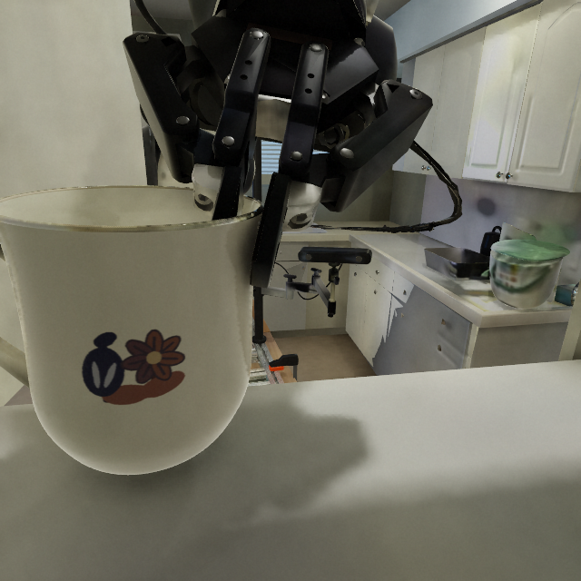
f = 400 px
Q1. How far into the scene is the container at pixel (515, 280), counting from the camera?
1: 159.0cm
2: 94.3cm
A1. 1

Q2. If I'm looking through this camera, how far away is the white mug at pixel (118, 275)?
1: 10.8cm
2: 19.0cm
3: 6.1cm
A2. 1

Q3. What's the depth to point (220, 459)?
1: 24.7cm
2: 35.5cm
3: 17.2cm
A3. 3

